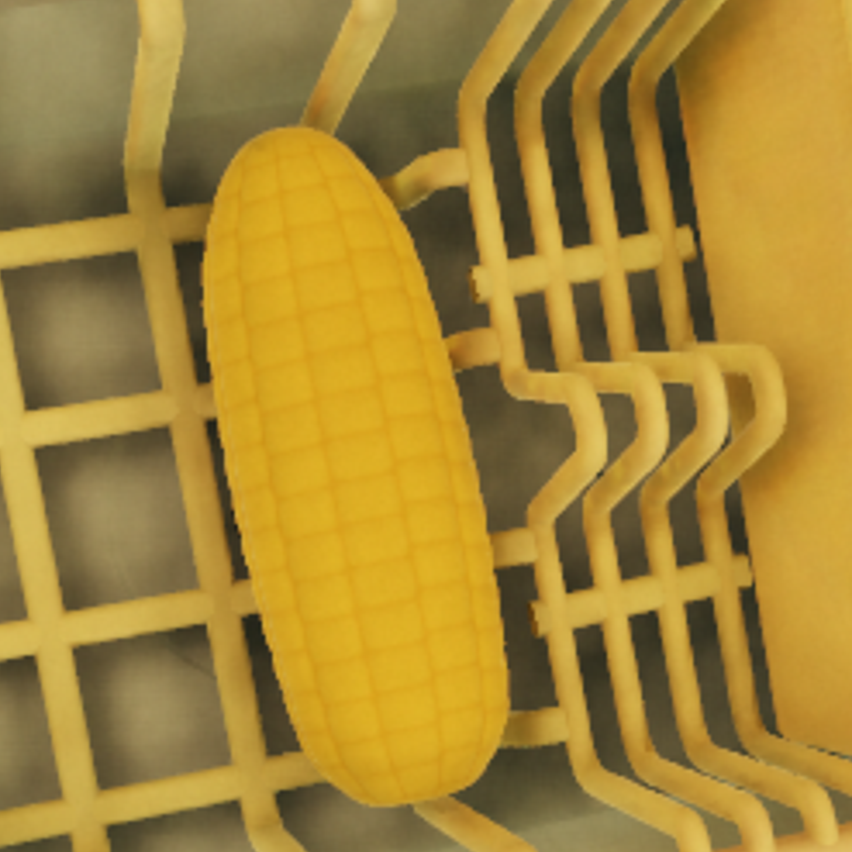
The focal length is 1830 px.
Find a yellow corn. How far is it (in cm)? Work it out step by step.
Position in the image: (312, 381)
Edges: (277, 128), (421, 799)
Size in pixels = sqrt((421 - 277)^2 + (799 - 128)^2) = 686 px
Physical size: about 8.9 cm
Depth = focal length * physical size / size in pixels = 1830 * 8.9 / 686 = 23.7 cm
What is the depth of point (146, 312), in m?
0.268
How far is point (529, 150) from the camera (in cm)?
25.7
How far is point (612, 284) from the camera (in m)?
0.259
